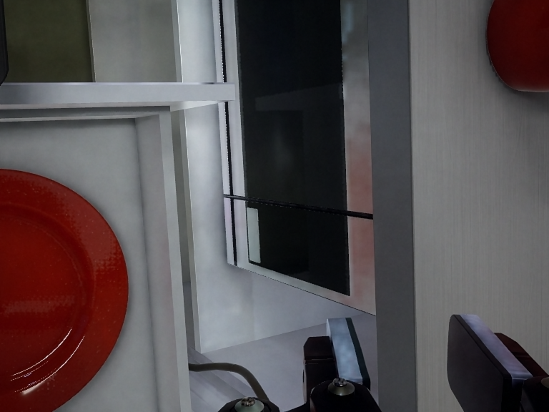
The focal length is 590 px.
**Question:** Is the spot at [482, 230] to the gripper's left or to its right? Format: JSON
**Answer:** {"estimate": "right"}

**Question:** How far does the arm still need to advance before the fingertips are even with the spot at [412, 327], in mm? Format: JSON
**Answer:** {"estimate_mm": 222}

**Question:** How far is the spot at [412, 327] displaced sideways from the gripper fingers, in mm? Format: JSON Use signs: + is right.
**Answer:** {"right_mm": 59}

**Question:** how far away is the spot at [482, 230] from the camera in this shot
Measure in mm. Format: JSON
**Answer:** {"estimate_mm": 426}

